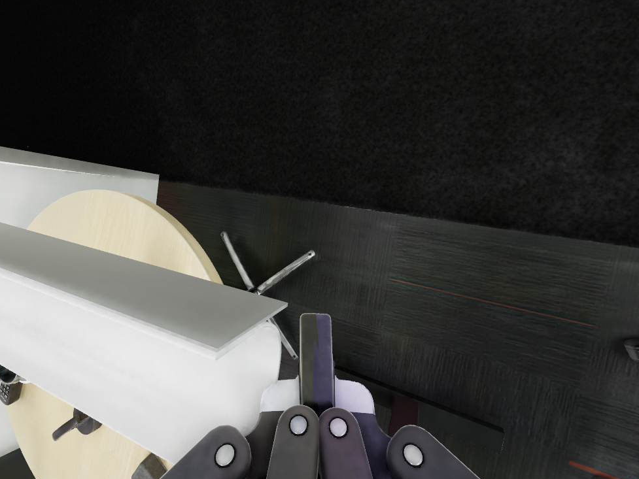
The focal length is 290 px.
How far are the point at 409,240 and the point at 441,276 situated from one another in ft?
0.529

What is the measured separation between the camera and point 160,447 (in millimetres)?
100

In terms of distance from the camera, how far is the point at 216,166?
131.4cm

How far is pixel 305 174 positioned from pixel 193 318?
1.136 m

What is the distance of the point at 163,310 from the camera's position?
0.074 metres

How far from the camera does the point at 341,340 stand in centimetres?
116.0

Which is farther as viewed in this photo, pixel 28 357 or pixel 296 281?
pixel 296 281

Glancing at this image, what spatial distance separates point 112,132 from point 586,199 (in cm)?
211.6

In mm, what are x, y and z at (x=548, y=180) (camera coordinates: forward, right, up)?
(908, 702, 187)

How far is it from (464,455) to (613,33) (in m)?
1.387

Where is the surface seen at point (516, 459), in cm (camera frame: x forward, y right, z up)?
(98.9, 62.5, -69.8)

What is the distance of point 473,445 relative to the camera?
1.028 metres

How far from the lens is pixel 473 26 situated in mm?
941

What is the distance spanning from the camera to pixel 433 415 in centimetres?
99.8

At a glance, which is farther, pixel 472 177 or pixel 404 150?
pixel 404 150

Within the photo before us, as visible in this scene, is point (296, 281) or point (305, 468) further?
point (296, 281)

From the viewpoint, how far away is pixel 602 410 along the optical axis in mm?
907
